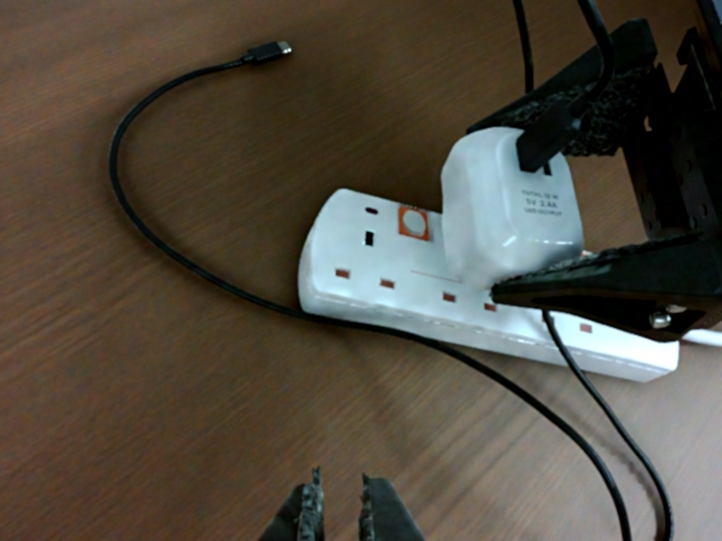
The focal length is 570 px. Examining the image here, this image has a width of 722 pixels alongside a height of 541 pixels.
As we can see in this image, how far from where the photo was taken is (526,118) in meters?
0.240

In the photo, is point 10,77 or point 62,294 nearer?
point 62,294

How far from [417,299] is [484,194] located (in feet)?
0.238

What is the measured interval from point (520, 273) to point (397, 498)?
150 mm

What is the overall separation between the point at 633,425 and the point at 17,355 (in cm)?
30.3

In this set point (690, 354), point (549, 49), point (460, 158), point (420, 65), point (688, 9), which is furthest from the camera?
point (688, 9)

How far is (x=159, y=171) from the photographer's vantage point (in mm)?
293

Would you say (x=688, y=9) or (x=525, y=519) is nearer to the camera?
(x=525, y=519)

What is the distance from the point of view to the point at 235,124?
1.052 feet

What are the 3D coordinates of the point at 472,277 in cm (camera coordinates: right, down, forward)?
(4.4, 0.3, 22.7)

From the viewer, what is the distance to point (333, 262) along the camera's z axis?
0.879 feet

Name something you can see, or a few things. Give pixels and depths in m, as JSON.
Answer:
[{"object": "black charging cable", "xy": [114, 175], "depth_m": 0.268}, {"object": "large usb plug", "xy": [535, 149], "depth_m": 0.212}, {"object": "white charger plug adapter", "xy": [533, 220], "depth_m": 0.215}, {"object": "small usb plug", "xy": [265, 53], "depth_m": 0.343}]

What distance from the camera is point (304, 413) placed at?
261mm

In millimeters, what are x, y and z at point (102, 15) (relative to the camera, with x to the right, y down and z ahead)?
(-148, -146, 327)

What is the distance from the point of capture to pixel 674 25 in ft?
1.679

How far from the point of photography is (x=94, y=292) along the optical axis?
0.257 metres

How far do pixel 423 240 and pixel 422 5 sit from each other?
0.220 metres

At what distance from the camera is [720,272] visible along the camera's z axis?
0.183m
